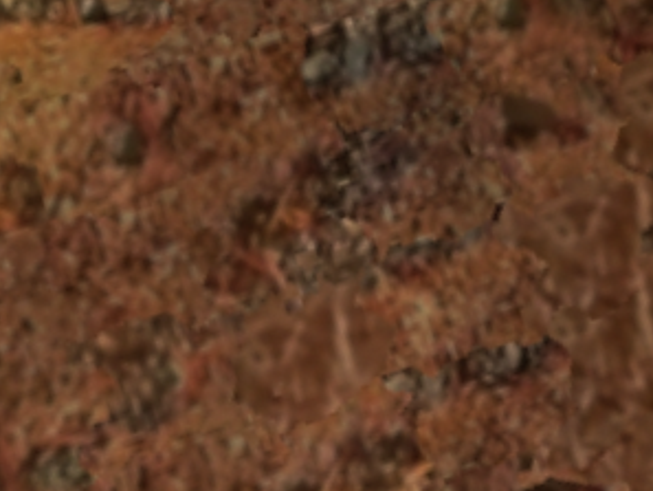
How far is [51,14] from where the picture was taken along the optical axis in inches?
25.23

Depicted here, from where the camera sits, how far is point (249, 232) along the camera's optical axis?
24.84 inches

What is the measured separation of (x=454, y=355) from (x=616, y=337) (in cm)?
11.9

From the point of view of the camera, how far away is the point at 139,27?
63.8cm

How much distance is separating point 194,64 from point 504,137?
0.768ft

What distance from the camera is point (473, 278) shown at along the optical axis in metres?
0.621

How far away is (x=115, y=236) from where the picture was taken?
25.02 inches

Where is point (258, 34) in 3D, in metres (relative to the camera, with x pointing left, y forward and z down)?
(0.050, 0.633, -0.156)

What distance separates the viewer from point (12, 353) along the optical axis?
2.092 ft

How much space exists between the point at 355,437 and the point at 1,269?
0.284 meters

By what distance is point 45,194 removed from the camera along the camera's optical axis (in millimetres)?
639

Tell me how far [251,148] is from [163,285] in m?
0.118

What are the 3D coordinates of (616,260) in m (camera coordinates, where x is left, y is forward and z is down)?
(-0.212, 0.615, 0.011)

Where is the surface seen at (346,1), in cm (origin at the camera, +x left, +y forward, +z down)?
(-1.5, 63.1, -18.0)

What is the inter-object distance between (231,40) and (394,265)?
0.668 feet

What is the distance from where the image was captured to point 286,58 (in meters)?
0.632

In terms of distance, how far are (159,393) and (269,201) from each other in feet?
0.523

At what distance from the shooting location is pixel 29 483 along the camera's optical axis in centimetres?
63.6
